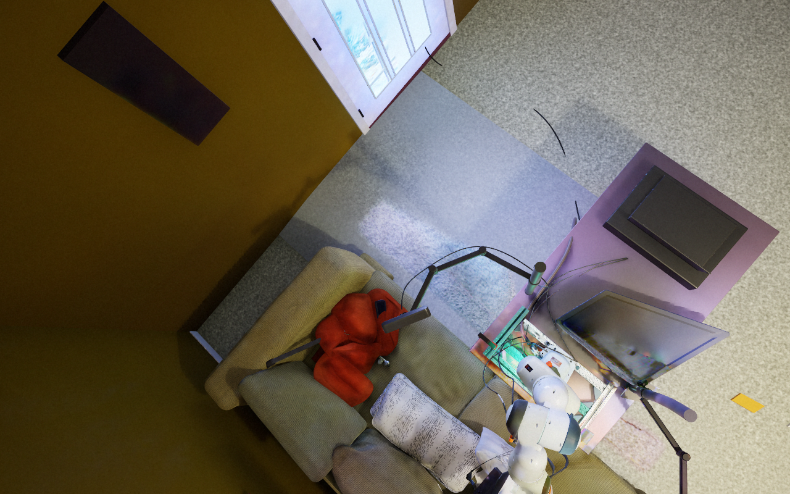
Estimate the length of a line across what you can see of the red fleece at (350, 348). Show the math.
Actual size ≈ 57.1 cm
Opposite edges: (329, 389), (381, 289)
Size in pixels = √((381 − 329)² + (389 − 289)²) = 113 px
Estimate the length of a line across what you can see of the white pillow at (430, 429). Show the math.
Actual size ≈ 25.5 cm
Opposite edges: (411, 456), (444, 412)
Size in pixels = √((444 − 411)² + (456 − 412)²) = 55 px
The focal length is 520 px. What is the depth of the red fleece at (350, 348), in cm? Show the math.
Distance = focal length × actual size / size in pixels = 520 × 57.1 / 113 = 262.8 cm
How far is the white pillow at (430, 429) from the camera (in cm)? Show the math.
Distance = focal length × actual size / size in pixels = 520 × 25.5 / 55 = 241.1 cm
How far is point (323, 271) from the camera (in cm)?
252.9
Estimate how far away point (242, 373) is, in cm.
251.0
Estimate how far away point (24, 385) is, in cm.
190.2
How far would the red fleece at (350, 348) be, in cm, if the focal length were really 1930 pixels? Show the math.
Distance = focal length × actual size / size in pixels = 1930 × 57.1 / 113 = 975.2 cm
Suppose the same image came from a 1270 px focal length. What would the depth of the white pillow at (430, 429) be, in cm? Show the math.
Distance = focal length × actual size / size in pixels = 1270 × 25.5 / 55 = 588.8 cm
